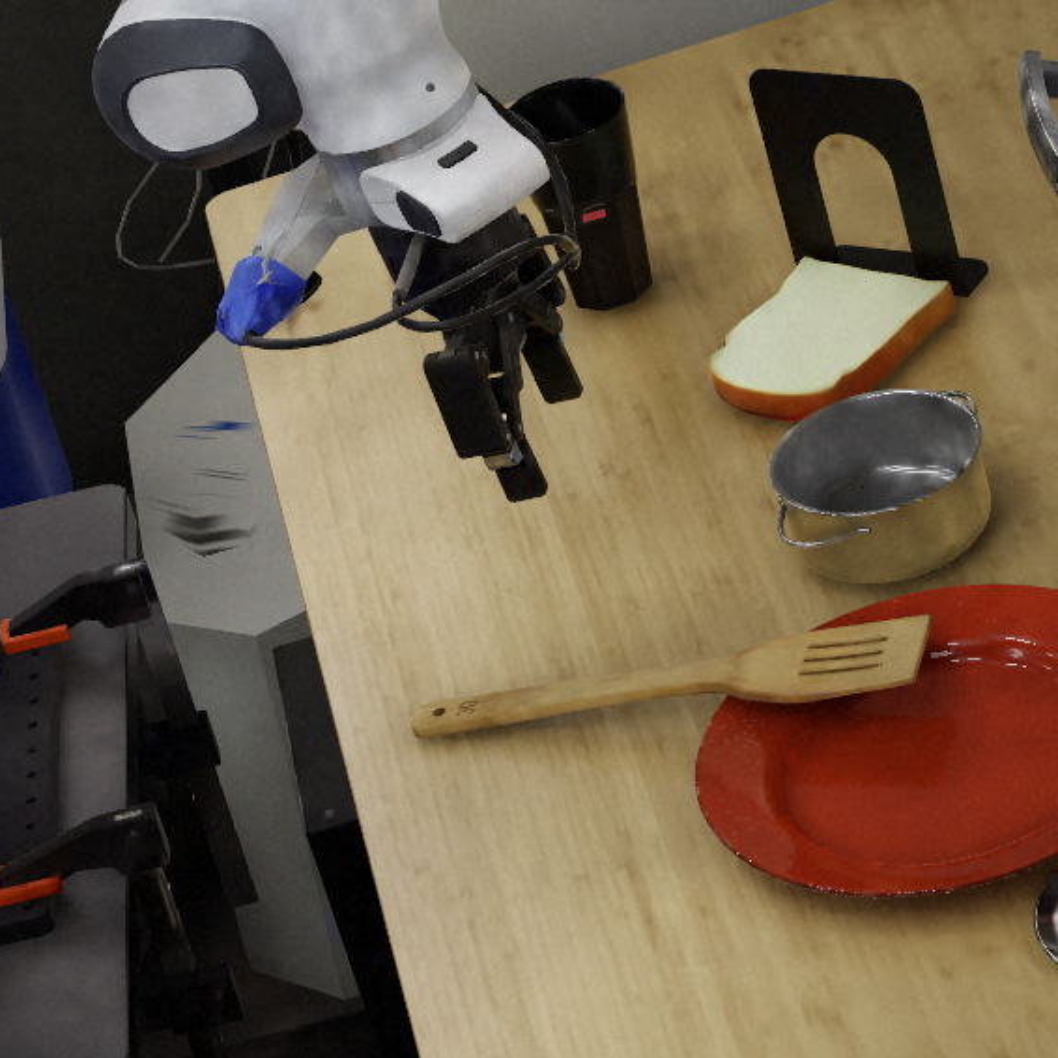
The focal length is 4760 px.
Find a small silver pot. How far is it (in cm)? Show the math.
Position in the image: (855, 475)
Edges: (779, 503), (984, 469)
Apparent span = √((984 − 779)² + (503 − 469)²) = 208 px
True span ≈ 11.5 cm
Depth = focal length × true span / apparent span = 4760 × 11.5 / 208 = 263.2 cm
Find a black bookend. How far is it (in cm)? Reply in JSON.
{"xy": [847, 103], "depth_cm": 281.6}
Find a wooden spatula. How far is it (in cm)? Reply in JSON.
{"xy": [787, 679], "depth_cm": 253.4}
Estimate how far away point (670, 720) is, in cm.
259.4
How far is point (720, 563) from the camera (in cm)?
270.3
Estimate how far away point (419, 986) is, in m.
2.464
